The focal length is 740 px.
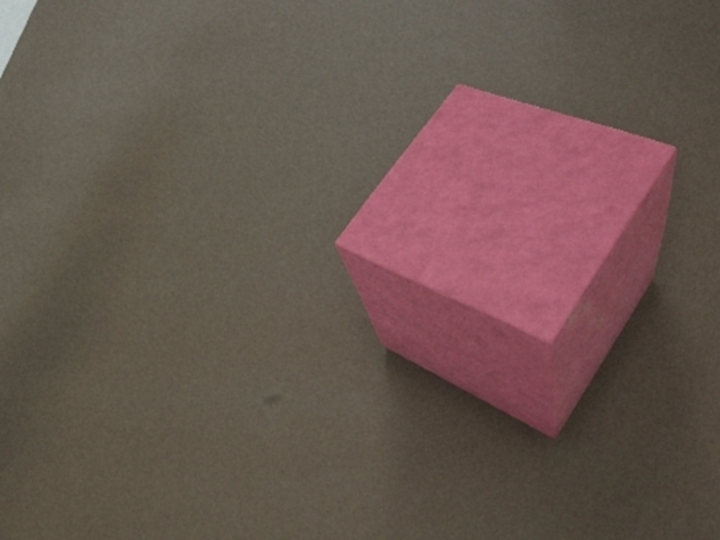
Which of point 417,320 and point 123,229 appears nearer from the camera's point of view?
point 417,320

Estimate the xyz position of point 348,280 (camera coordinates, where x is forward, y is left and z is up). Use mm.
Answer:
(264, 4, -4)

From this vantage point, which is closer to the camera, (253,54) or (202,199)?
(202,199)

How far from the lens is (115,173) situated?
1.060 ft

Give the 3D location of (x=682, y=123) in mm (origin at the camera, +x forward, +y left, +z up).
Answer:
(265, -110, 50)

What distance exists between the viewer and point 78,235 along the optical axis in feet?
1.01

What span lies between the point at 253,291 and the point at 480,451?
10.1 centimetres

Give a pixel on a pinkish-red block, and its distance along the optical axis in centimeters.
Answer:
(542, 283), 17.5 centimeters

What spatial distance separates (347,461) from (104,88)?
0.23 m

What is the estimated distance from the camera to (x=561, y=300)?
0.562 feet

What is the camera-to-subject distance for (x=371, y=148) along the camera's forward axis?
0.29 meters

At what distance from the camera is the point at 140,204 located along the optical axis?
310mm

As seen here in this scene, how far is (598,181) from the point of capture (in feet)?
0.61

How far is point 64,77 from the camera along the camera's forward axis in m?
0.37

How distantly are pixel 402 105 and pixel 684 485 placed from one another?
17.2cm

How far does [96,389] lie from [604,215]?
0.608ft

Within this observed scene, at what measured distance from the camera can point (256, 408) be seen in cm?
24.6

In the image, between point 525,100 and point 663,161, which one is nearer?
point 663,161
